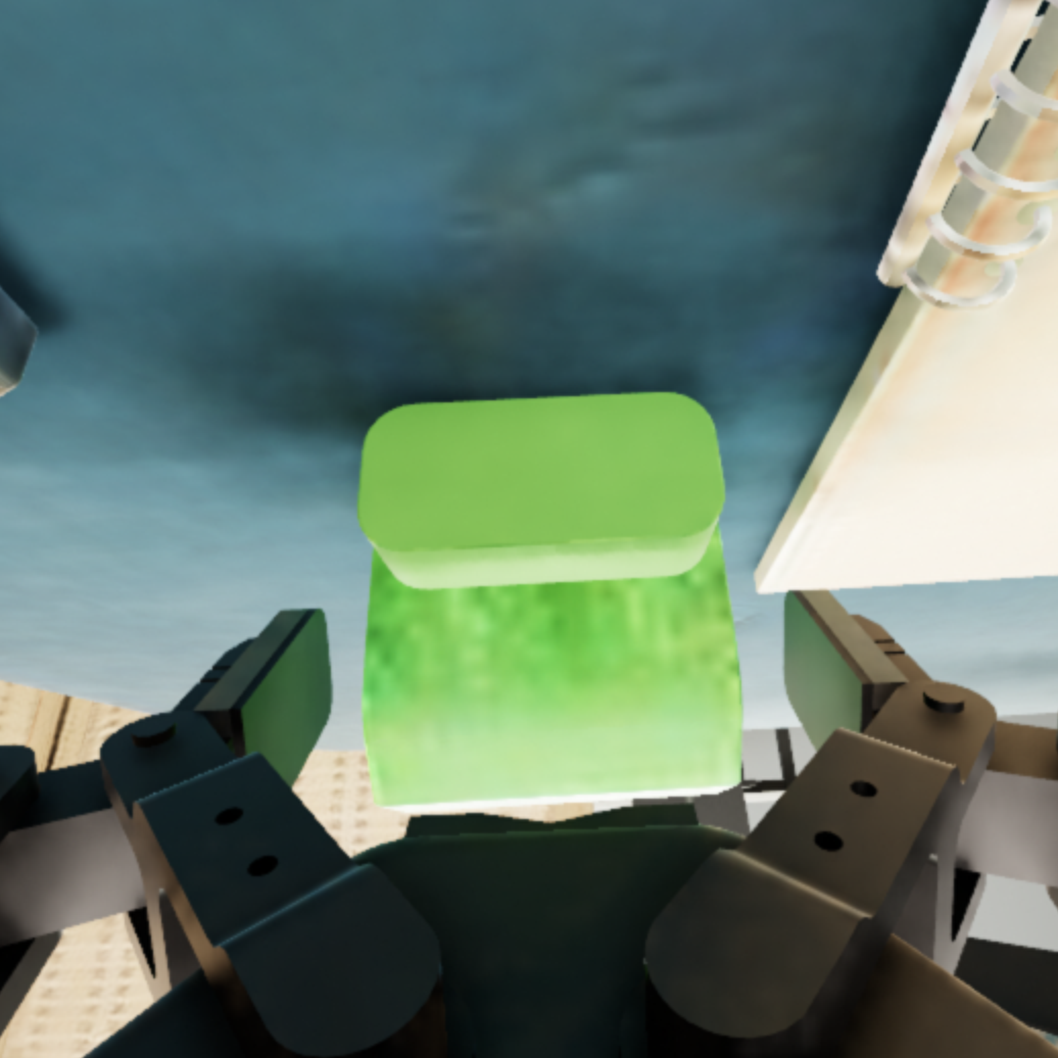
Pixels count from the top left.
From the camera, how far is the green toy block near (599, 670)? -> Roughly 0.127 m.
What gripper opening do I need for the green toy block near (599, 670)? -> Roughly 0.062 m.
